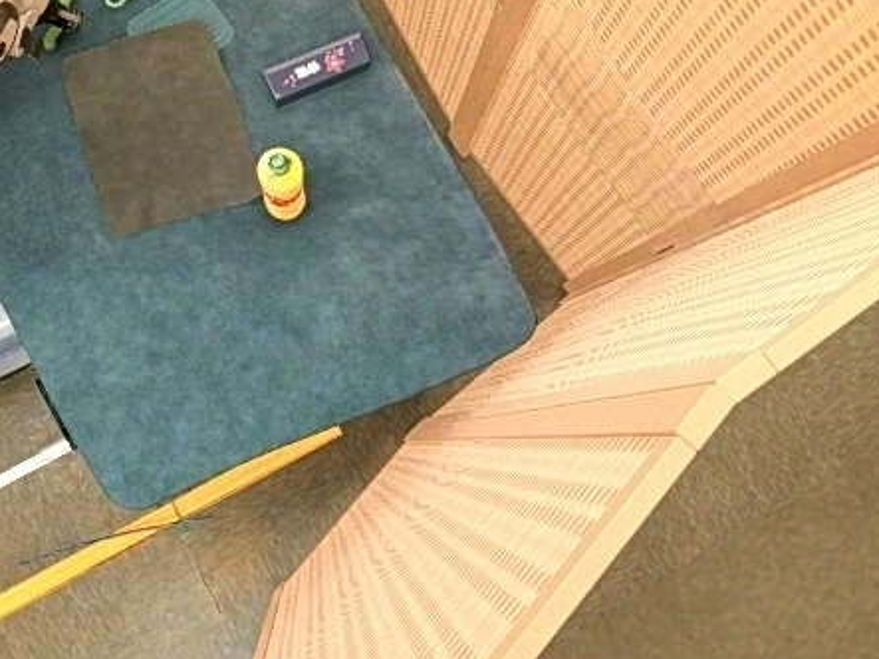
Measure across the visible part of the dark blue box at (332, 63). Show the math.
Real span ≈ 16.7 cm
Opposite edges: (268, 90), (368, 49)
Span in the image = √((368 − 268)² + (90 − 49)²) = 108 px
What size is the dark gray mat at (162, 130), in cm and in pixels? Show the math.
Real span ≈ 29.5 cm
Opposite edges: (135, 36), (188, 218)
Span in the image = √((188 − 135)² + (218 − 36)²) = 190 px
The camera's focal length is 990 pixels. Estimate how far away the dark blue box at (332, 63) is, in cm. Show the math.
Distance from the camera = focal length × real span / span in the image = 990 × 16.7 / 108 = 153.1 cm
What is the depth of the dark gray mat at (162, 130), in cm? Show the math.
Distance from the camera = focal length × real span / span in the image = 990 × 29.5 / 190 = 153.7 cm
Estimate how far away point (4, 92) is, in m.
1.525
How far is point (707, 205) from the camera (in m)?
1.419
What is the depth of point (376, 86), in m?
1.558
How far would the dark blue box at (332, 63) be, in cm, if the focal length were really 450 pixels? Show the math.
Distance from the camera = focal length × real span / span in the image = 450 × 16.7 / 108 = 69.6 cm
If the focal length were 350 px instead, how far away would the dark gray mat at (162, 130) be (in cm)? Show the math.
Distance from the camera = focal length × real span / span in the image = 350 × 29.5 / 190 = 54.3 cm
